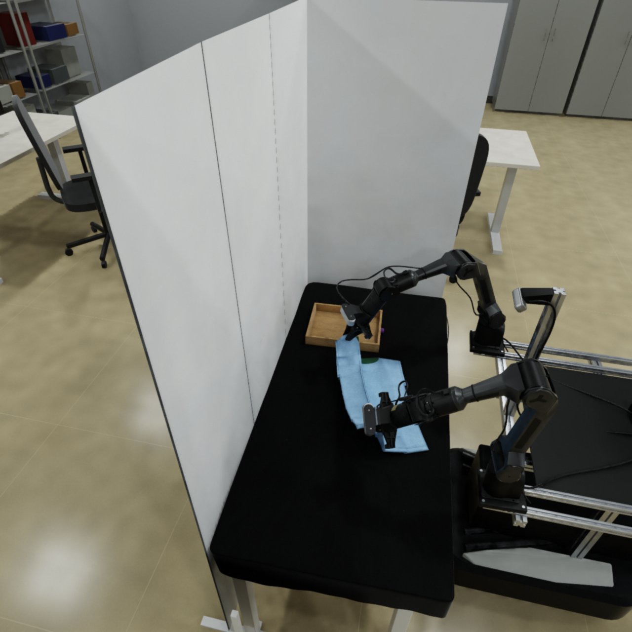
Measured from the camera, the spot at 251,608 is 1.46 m away.
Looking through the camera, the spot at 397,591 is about 1.11 m away.
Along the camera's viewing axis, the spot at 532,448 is 1.41 m out.
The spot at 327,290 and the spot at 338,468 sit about 0.88 m from each other.
